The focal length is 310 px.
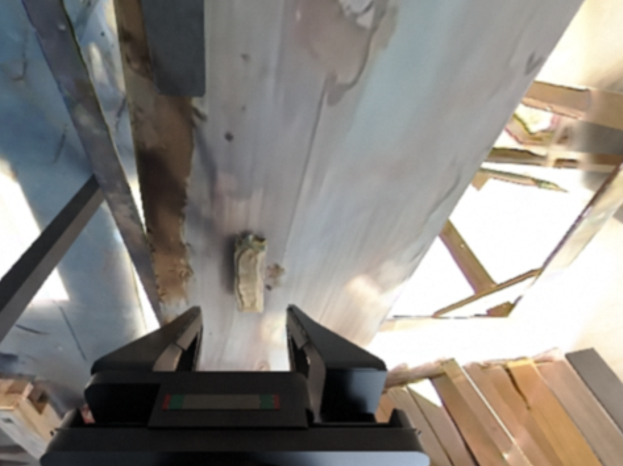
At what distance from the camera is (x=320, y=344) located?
0.115 m

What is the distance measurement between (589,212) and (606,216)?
0.023 meters

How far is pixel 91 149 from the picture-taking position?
27.2cm

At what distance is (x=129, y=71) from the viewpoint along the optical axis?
0.434ft

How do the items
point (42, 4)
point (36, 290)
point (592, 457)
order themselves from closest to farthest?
point (42, 4)
point (36, 290)
point (592, 457)

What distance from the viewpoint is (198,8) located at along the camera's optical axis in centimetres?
12.6

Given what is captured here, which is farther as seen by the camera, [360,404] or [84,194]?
[84,194]

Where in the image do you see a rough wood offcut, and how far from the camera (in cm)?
(250, 288), 19.6 cm

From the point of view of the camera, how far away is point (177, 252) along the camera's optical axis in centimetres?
18.6

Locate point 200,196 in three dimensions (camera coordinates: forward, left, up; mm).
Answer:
(168, 66, 18)

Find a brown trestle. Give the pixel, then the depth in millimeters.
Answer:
(526, 294), 466 millimeters

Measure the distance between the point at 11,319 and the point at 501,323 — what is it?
77.5 cm

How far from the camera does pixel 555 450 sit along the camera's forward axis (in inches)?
57.65

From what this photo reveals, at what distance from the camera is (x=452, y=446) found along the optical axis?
1.382 meters

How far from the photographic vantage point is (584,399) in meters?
1.568

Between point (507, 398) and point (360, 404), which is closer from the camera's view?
point (360, 404)

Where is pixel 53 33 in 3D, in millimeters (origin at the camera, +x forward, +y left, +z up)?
(226, 202, 148)

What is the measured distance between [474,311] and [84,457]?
50.5 centimetres

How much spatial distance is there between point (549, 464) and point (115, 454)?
188.9 cm
